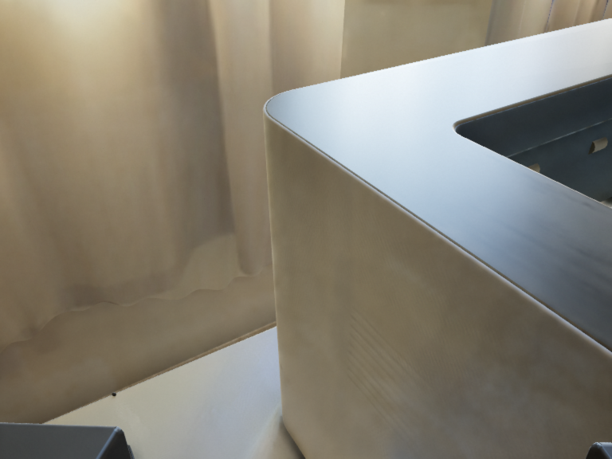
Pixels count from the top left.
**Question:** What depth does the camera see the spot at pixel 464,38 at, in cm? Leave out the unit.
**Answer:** 117

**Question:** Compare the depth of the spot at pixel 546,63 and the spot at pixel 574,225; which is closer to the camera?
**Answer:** spot at pixel 574,225

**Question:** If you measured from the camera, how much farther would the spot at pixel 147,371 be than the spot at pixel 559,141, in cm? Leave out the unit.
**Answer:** 83

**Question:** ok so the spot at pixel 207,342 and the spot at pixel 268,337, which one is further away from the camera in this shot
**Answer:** spot at pixel 207,342

